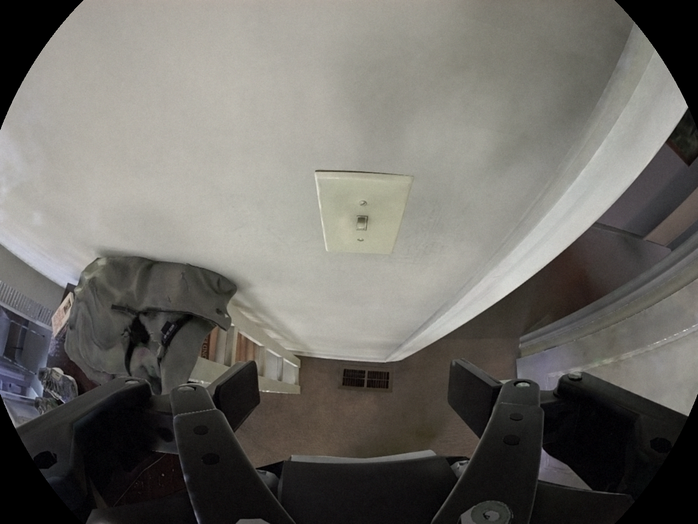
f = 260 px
distance from camera to the crumpled gray garment located at (109, 327) - 11.8 inches
depth of the light switch located at (349, 192) - 8.1 inches
real distance the spot at (426, 195) to the light switch located at (349, 192) - 2.6 inches
the spot at (338, 292) range from camera - 17.0 inches
